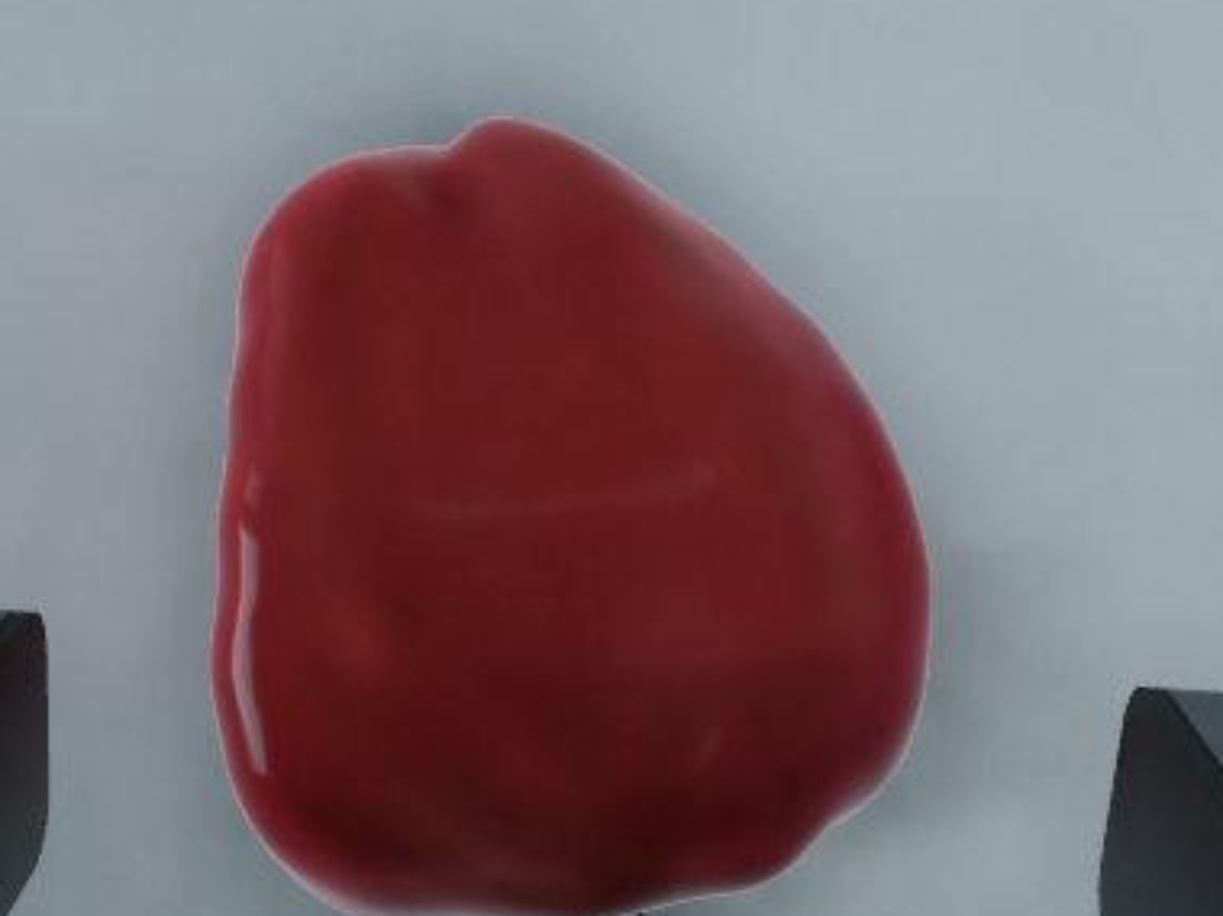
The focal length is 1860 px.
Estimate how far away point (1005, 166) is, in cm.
21.5
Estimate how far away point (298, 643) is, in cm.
15.3
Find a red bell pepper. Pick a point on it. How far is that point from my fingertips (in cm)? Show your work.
Where the fingertips would meet: pixel (579, 729), depth: about 15.3 cm
Red bell pepper: pixel (482, 495), depth: about 15.3 cm
Ahead = object depth - fingertip depth = 15.3 - 15.3 = 0.0 cm
Right of the fingertips: about -0.8 cm
Down from the fingertips: about -1.9 cm
Straight-line distance = sqrt(ahead^2 + right^2 + down^2) = sqrt(0.0^2 + (-0.8)^2 + (-1.9)^2) = 2.1 cm
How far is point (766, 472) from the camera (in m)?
0.154
